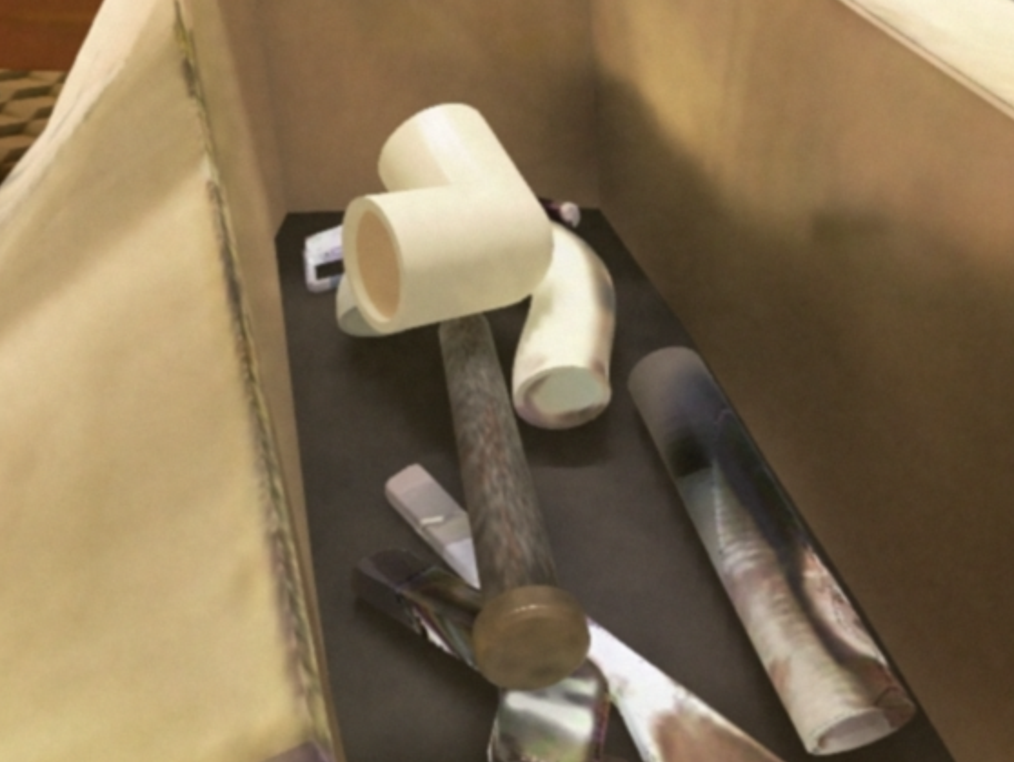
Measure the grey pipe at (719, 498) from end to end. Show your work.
Actual size ≈ 11.7 cm
Endpoints: (636, 363), (870, 743)
Size in the image = √((870 − 636)² + (743 − 363)²) = 446 px
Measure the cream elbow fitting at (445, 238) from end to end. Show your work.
Actual size ≈ 6.5 cm
Endpoints: (417, 115), (463, 316)
Size in the image = √((463 − 417)² + (316 − 115)²) = 206 px
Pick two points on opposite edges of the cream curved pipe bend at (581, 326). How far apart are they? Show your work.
Actual size ≈ 2.8 cm
Endpoints: (525, 322), (614, 329)
Size in the image = √((614 − 525)² + (329 − 322)²) = 89 px
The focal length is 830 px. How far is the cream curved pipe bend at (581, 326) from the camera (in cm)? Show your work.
Distance = focal length × actual size ÷ size in the image = 830 × 2.8 ÷ 89 = 26.1 cm
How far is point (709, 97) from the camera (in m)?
0.240
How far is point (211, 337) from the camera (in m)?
0.080
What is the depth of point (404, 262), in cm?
22.0
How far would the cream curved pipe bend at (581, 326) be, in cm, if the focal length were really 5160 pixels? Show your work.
Distance = focal length × actual size ÷ size in the image = 5160 × 2.8 ÷ 89 = 162.3 cm
